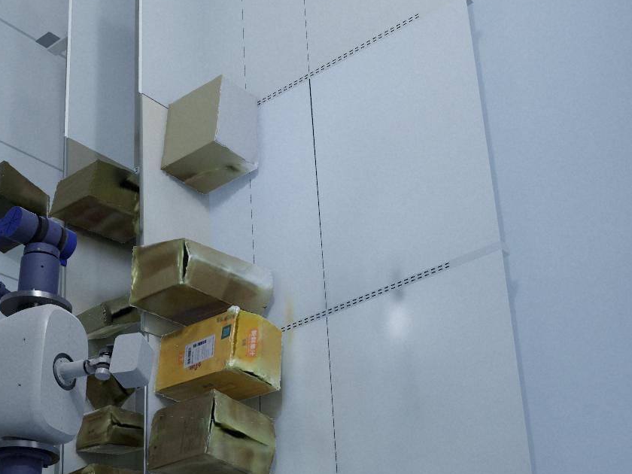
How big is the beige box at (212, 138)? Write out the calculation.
Real size ≈ 42.5 cm
Edges: (205, 194), (221, 74)
Size in the image = √((221 − 205)² + (194 − 74)²) = 121 px
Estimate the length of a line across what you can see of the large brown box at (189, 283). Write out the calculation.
Real size ≈ 44.0 cm
Edges: (132, 262), (264, 311)
Size in the image = √((264 − 132)² + (311 − 262)²) = 141 px
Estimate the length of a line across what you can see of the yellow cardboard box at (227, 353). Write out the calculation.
Real size ≈ 39.8 cm
Edges: (159, 353), (281, 353)
Size in the image = 281 − 159 = 122 px
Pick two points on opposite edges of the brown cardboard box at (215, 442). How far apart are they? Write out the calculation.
Real size ≈ 38.5 cm
Edges: (151, 427), (273, 456)
Size in the image = √((273 − 151)² + (456 − 427)²) = 125 px
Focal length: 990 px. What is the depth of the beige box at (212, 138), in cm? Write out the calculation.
Depth = focal length × real size ÷ size in the image = 990 × 42.5 ÷ 121 = 347.7 cm
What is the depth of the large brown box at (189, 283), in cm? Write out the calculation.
Depth = focal length × real size ÷ size in the image = 990 × 44.0 ÷ 141 = 308.9 cm
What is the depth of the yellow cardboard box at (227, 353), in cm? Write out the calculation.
Depth = focal length × real size ÷ size in the image = 990 × 39.8 ÷ 122 = 323.0 cm
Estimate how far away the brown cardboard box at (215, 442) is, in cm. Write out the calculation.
Depth = focal length × real size ÷ size in the image = 990 × 38.5 ÷ 125 = 304.9 cm
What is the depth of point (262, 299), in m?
3.223
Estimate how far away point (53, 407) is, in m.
2.293
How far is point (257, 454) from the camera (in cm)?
300.5
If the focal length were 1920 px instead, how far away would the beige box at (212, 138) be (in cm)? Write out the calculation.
Depth = focal length × real size ÷ size in the image = 1920 × 42.5 ÷ 121 = 674.4 cm
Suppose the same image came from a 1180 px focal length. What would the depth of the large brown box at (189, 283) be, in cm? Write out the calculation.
Depth = focal length × real size ÷ size in the image = 1180 × 44.0 ÷ 141 = 368.2 cm
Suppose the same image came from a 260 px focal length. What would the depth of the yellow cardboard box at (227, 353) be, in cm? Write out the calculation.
Depth = focal length × real size ÷ size in the image = 260 × 39.8 ÷ 122 = 84.8 cm
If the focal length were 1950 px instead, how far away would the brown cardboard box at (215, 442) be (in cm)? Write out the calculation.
Depth = focal length × real size ÷ size in the image = 1950 × 38.5 ÷ 125 = 600.6 cm
